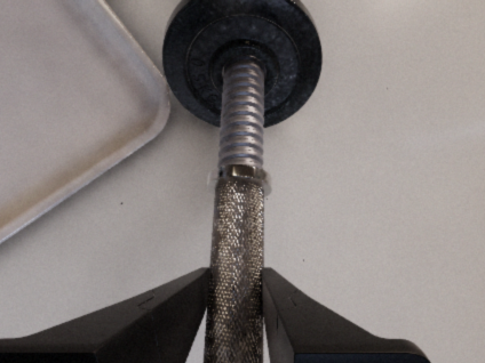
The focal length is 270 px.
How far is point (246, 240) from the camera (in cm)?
12.0
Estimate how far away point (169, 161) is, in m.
0.196
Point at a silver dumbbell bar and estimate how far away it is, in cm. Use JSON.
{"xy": [240, 279], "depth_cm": 11.4}
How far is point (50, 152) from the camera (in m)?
0.170
